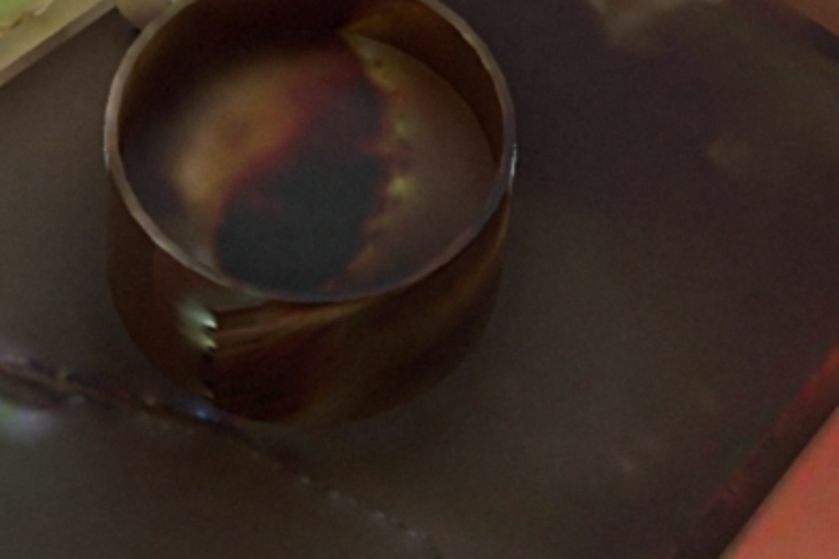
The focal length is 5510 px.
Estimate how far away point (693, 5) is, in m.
0.603
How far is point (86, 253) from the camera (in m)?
0.585
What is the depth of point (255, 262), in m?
0.565
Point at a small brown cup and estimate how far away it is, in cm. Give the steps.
Location: (292, 202)
Endpoints: (106, 194), (511, 194)
Apparent size = 511 - 106 = 405 px
Actual size ≈ 4.1 cm
Depth = focal length × actual size / apparent size = 5510 × 4.1 / 405 = 55.8 cm
